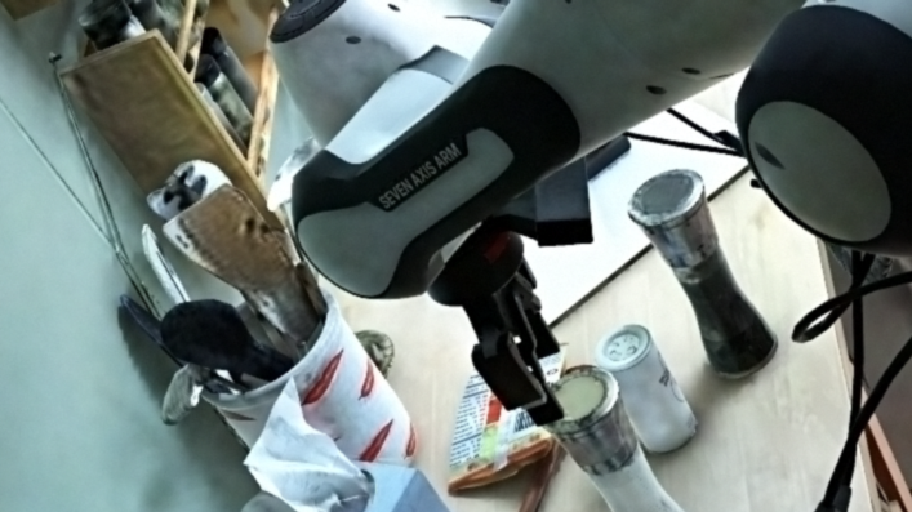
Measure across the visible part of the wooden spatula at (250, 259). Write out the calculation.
True span ≈ 14.9 cm
Edges: (194, 203), (317, 326)
Apparent span = √((317 − 194)² + (326 − 203)²) = 174 px
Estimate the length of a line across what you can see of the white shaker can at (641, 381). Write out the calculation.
True span ≈ 12.0 cm
Edges: (613, 330), (679, 449)
Apparent span = √((679 − 613)² + (449 − 330)²) = 136 px
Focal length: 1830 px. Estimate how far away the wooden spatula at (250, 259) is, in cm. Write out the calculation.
Distance = focal length × true span / apparent span = 1830 × 14.9 / 174 = 156.7 cm
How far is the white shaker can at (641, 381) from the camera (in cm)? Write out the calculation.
Distance = focal length × true span / apparent span = 1830 × 12.0 / 136 = 161.5 cm
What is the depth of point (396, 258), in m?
1.008
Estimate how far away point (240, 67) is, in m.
1.777
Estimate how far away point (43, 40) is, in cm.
156.4
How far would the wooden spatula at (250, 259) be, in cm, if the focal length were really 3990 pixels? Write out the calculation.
Distance = focal length × true span / apparent span = 3990 × 14.9 / 174 = 341.7 cm
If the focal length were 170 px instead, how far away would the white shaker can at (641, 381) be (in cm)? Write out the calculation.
Distance = focal length × true span / apparent span = 170 × 12.0 / 136 = 15.0 cm
